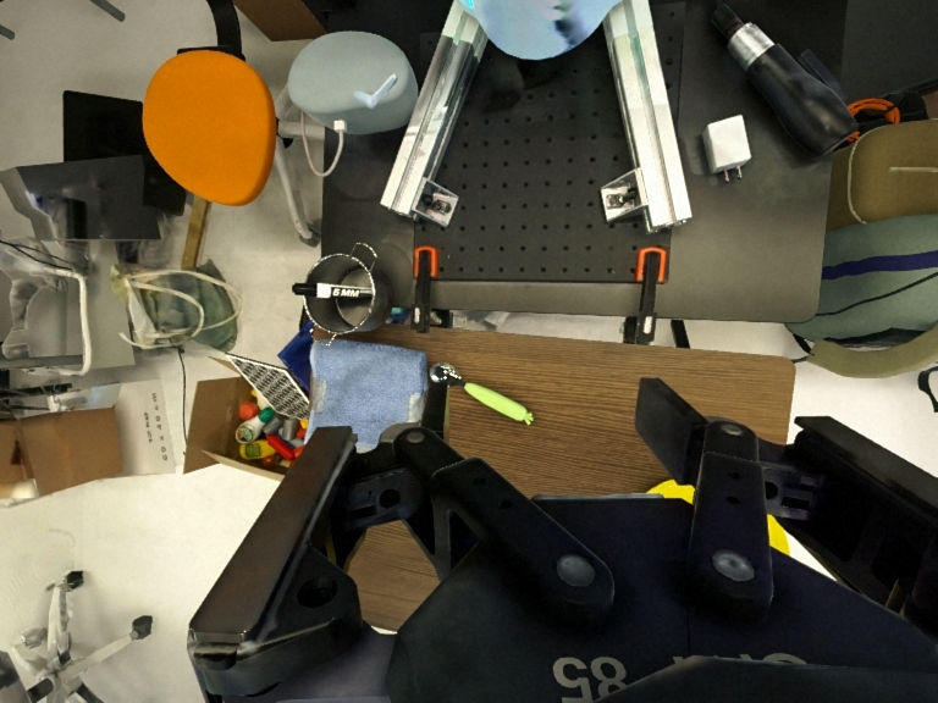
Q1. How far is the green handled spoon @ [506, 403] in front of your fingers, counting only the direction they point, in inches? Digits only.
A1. 14

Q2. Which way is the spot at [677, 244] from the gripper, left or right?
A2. right

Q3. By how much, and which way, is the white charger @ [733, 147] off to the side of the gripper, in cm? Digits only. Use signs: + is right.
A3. 26

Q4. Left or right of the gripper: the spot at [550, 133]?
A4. right

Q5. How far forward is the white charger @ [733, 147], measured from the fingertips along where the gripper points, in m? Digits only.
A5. 0.35

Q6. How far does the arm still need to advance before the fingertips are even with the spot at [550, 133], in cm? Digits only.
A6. 41

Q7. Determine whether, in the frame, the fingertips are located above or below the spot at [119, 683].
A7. above

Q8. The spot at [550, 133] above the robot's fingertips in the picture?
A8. yes

